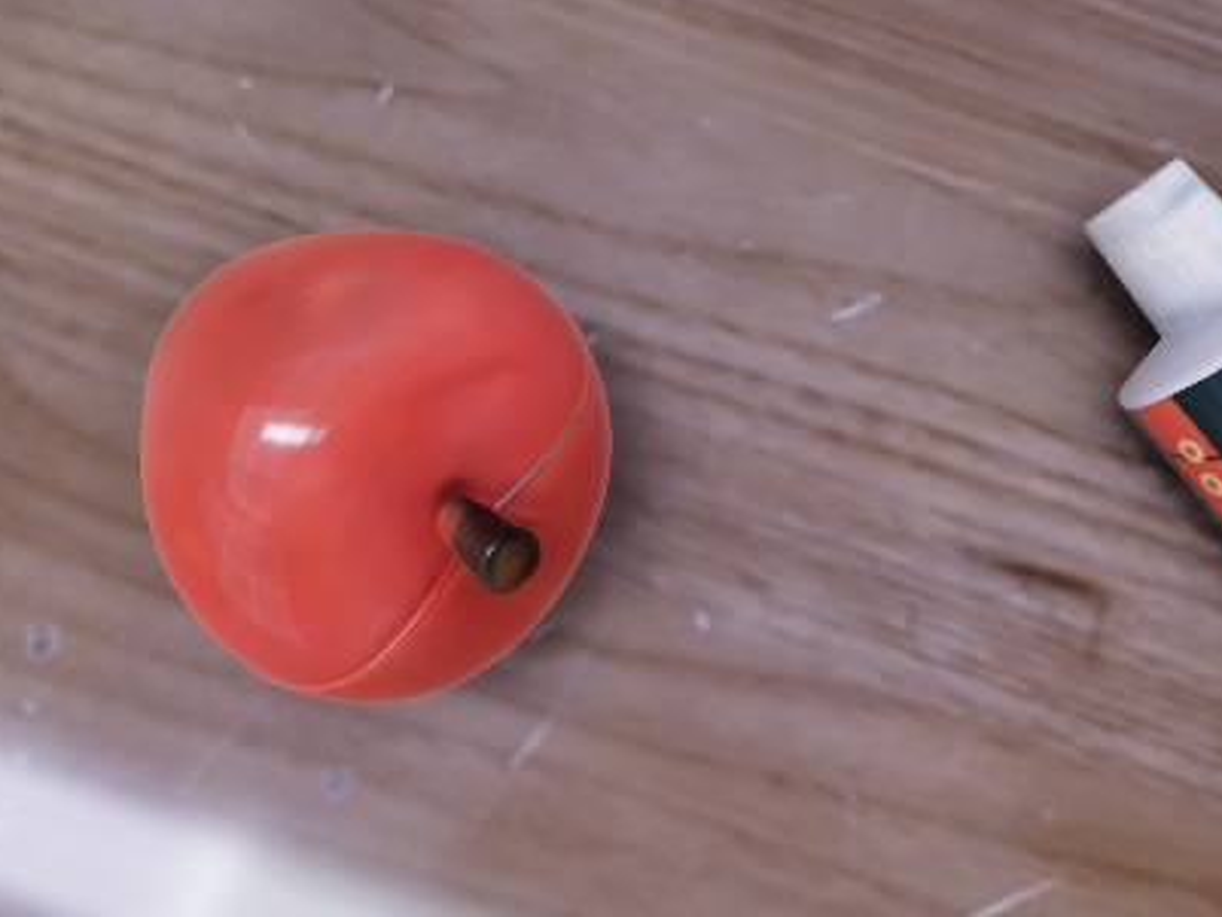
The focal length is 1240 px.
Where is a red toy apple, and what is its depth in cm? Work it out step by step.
Location: (455, 434)
Edge pixels: (376, 228), (376, 702)
Span in the image = 702 − 228 = 474 px
Physical span ≈ 5.4 cm
Depth = focal length × physical span / span in the image = 1240 × 5.4 / 474 = 14.1 cm
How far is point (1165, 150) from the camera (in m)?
0.210
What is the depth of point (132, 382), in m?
0.185
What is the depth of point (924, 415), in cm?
19.3
